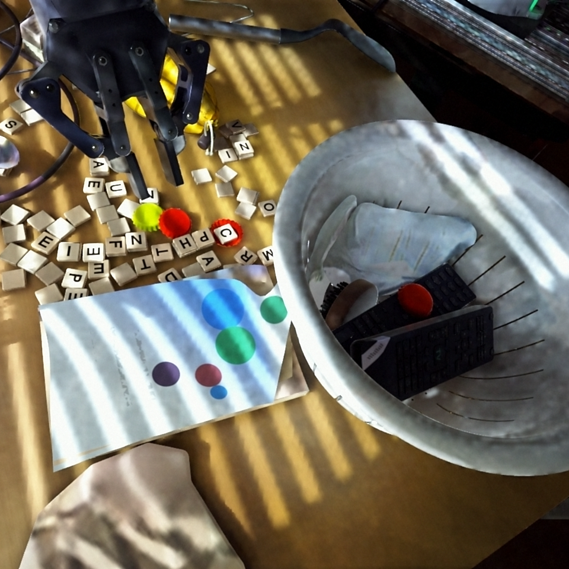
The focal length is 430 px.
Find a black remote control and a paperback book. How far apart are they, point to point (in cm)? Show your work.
Black remote control: at (451, 347), depth: about 34.4 cm
Paperback book: at (159, 373), depth: about 34.2 cm
Difference in the image plane: about 23.6 cm
Depth difference = 34.4 - 34.2 = 0.2 cm
Distance = sqrt(difference in the image plane^2 + depth difference^2) = sqrt(23.6^2 + 0.2^2) = 23.6 cm
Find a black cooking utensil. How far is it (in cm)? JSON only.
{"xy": [230, 28], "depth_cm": 59.7}
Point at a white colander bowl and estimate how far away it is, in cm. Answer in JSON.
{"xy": [514, 429], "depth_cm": 28.2}
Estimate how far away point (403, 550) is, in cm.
33.7
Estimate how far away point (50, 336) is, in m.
0.332
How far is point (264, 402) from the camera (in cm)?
35.2
